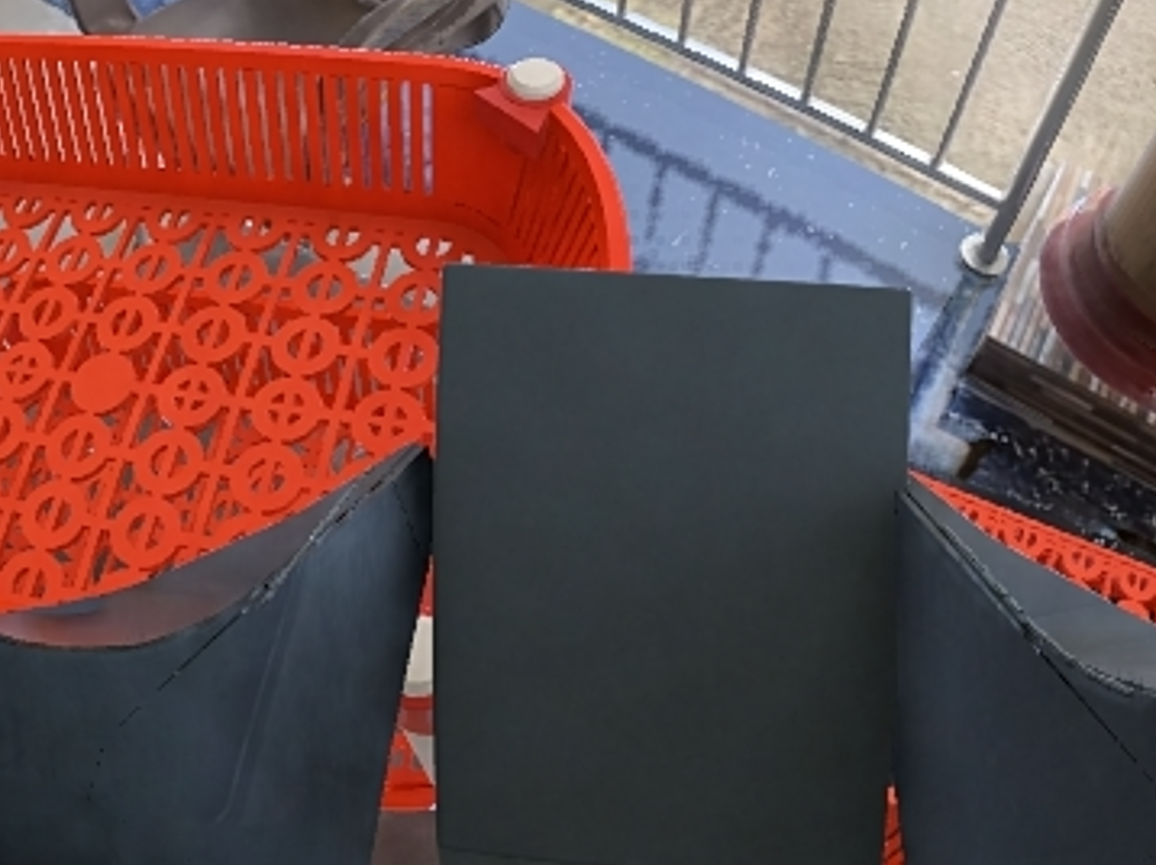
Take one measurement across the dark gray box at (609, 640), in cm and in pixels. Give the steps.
Physical size ≈ 6.0 cm
Edge pixels: (433, 631), (896, 655)
Size in the image = √((896 − 433)² + (655 − 631)²) = 464 px
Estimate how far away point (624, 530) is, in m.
0.131
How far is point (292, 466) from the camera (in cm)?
29.4
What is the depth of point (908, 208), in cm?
165.8
